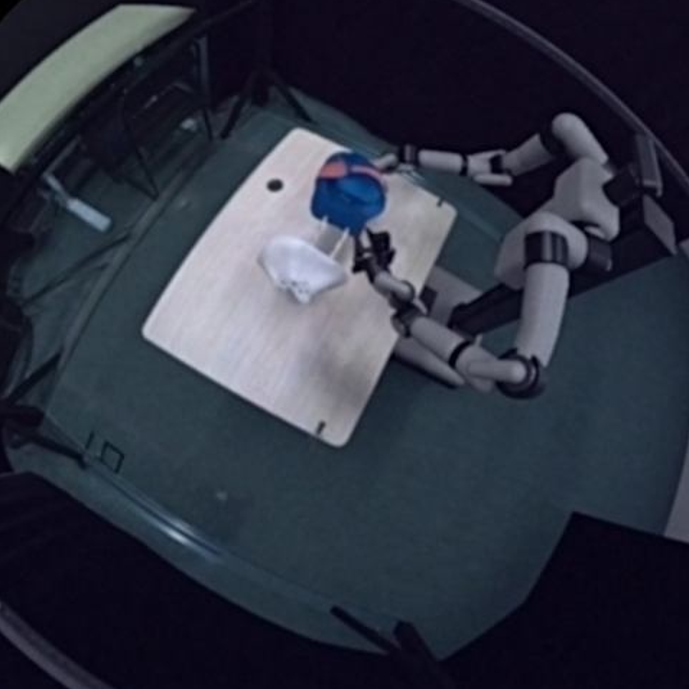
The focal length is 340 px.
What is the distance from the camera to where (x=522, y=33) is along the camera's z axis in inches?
30.05

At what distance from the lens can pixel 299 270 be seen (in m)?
0.62

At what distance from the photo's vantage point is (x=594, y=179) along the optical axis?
52.0cm

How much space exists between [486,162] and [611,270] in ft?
1.53

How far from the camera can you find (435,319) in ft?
4.82

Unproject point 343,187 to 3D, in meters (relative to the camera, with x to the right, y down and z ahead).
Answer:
(-0.007, -0.359, 0.732)

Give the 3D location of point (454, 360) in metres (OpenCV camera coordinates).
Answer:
(0.202, 0.028, 0.612)

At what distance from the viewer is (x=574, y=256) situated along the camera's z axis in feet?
1.66

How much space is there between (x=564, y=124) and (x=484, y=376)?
62.2 centimetres

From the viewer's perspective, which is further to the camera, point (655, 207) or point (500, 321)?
point (500, 321)

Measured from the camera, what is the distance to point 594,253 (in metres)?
0.49

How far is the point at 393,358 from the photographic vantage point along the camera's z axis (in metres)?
1.51

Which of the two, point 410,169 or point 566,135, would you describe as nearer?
point 566,135

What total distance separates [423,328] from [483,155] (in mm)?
609

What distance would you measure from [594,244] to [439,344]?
1.175 ft

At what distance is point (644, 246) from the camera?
0.52 m

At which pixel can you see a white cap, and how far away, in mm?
(299, 273), 620 mm

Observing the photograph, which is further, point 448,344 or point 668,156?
point 668,156
